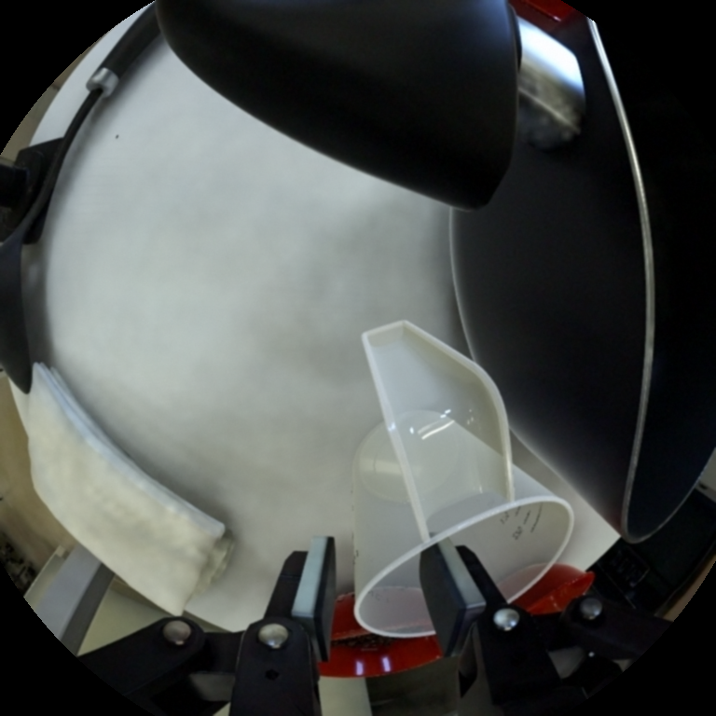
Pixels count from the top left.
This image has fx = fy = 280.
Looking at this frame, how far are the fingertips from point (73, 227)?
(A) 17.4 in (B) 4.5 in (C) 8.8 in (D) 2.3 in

C

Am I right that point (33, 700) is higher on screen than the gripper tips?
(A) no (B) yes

A

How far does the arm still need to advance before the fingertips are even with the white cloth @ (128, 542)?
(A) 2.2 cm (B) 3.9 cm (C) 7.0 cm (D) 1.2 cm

B

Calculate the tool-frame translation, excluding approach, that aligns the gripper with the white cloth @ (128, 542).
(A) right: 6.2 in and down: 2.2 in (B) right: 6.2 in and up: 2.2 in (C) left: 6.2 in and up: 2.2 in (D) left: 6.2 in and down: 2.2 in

D

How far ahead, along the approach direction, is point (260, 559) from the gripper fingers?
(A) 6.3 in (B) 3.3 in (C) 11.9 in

B

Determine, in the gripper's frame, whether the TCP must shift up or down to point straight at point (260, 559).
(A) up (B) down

B

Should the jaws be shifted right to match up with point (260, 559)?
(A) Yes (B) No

B

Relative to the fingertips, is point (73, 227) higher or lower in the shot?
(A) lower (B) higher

B

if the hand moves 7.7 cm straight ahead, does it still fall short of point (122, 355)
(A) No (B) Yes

A

